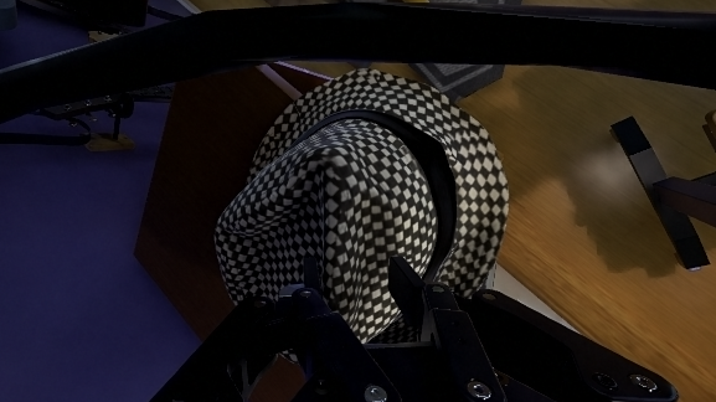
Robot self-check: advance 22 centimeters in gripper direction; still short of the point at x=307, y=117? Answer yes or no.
No
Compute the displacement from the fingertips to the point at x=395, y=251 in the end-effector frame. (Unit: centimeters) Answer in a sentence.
The point at x=395, y=251 is 3.0 centimeters right, 0.5 centimeters up and 1.7 centimeters forward.
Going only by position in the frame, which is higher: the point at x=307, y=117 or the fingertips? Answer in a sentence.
The point at x=307, y=117 is higher in the frame.
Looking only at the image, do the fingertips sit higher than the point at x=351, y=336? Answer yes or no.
Yes.
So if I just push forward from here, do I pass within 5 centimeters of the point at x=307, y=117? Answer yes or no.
No
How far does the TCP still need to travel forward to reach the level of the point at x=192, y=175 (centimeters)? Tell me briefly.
24.9 centimeters along the approach axis.
